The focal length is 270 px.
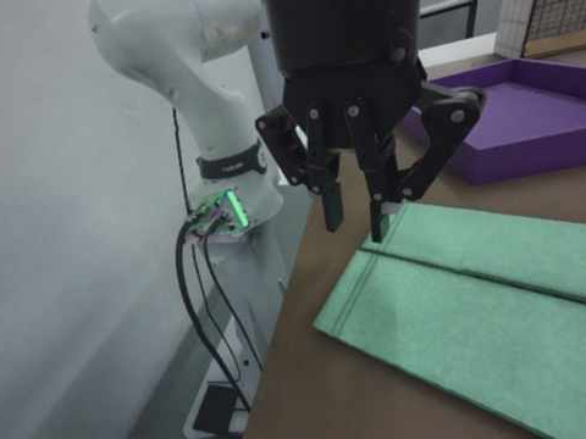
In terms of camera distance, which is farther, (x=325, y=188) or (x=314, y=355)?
(x=325, y=188)

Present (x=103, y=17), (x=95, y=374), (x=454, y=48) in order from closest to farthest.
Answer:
(x=103, y=17), (x=95, y=374), (x=454, y=48)

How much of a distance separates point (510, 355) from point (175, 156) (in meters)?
1.058

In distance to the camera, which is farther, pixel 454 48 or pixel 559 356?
pixel 454 48

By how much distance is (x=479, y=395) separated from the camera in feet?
0.460

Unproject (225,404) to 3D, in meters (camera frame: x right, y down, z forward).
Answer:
(-0.223, 0.590, 0.838)

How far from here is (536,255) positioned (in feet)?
0.649

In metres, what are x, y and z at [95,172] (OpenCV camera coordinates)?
(-0.547, -0.130, 0.686)

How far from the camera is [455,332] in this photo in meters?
0.166

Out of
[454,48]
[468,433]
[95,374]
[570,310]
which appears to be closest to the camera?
[468,433]

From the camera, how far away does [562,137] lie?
26.5cm

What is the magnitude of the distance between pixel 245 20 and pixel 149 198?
2.194 feet

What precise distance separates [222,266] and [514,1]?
0.838 meters

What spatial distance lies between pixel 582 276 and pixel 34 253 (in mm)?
841

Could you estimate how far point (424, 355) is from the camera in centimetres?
15.8

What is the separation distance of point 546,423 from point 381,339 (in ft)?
0.234

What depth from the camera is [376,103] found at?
14.9 centimetres

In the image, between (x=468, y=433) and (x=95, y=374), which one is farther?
(x=95, y=374)

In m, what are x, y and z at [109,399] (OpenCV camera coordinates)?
(-0.523, 0.509, 0.707)

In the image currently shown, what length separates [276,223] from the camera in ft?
5.373

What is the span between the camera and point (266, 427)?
0.486 ft

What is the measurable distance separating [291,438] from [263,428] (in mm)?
16

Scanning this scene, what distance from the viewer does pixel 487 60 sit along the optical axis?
676 millimetres
